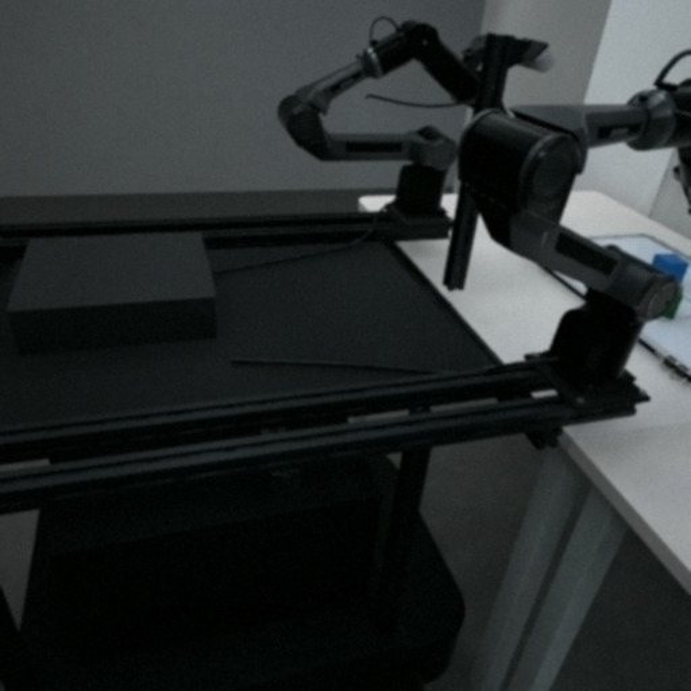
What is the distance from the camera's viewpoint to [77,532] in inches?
33.80

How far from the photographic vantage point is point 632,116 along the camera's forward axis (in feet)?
1.787

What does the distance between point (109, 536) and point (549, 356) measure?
66.4 cm

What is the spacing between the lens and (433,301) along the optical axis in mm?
1013

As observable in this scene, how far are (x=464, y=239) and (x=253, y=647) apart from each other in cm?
78.5

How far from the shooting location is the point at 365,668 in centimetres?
104.4

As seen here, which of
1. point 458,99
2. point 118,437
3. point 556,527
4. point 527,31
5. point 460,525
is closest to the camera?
point 118,437

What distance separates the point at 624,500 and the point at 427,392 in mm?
264

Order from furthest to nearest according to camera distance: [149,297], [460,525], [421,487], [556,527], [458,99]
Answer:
[460,525] → [458,99] → [556,527] → [421,487] → [149,297]

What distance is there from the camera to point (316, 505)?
934 millimetres

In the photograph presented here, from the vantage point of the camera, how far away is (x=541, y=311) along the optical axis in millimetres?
1095

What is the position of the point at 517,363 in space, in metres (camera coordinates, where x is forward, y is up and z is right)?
(0.765, -0.023, 0.221)

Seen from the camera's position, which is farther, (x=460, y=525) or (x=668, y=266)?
(x=460, y=525)

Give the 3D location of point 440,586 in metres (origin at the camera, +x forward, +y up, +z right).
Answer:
(1.215, -0.492, 0.194)

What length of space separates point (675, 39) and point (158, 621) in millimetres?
1715

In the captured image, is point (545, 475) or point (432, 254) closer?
point (545, 475)

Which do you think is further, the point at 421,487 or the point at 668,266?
the point at 668,266

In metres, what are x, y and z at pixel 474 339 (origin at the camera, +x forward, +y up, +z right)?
(0.923, 0.009, 0.200)

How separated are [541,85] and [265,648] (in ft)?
6.103

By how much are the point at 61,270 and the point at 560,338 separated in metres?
0.690

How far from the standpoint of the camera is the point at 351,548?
1.013m

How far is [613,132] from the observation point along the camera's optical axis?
53.8cm

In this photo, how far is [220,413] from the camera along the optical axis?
67.8 cm
